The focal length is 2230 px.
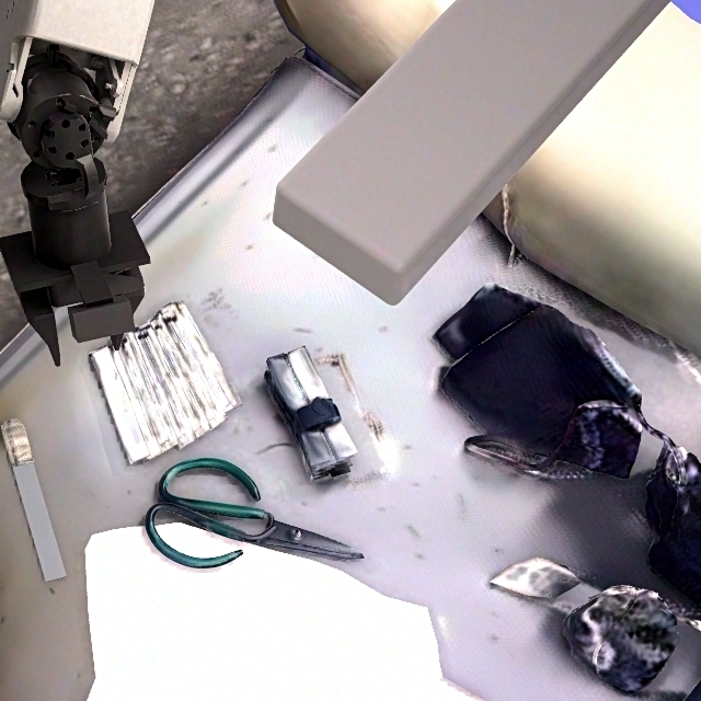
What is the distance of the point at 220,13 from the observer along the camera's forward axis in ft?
10.203

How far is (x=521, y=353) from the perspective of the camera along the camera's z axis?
6.243 feet

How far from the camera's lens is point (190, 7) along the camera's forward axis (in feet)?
10.203

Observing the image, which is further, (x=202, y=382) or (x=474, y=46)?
(x=202, y=382)

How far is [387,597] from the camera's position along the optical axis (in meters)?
1.812

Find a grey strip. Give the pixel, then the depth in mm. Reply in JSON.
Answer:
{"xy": [20, 454], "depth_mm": 1842}

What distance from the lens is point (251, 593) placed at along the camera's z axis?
1799mm

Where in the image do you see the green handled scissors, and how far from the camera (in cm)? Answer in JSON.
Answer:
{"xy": [275, 531], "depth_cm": 182.5}

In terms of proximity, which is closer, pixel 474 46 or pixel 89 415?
pixel 474 46

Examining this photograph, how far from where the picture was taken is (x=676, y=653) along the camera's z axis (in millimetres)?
1817

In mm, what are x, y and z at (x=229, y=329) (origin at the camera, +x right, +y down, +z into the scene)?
(-104, -18, 1925)

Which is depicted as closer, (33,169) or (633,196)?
(33,169)

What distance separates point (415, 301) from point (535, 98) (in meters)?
0.958

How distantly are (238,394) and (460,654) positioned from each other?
11.53 inches

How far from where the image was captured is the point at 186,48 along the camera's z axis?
3.074 meters

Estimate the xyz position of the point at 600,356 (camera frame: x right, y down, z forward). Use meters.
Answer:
(0.212, 0.005, 1.895)

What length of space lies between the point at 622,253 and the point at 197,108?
1.251 meters

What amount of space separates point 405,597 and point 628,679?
0.190 metres

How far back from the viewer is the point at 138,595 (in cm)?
179.1
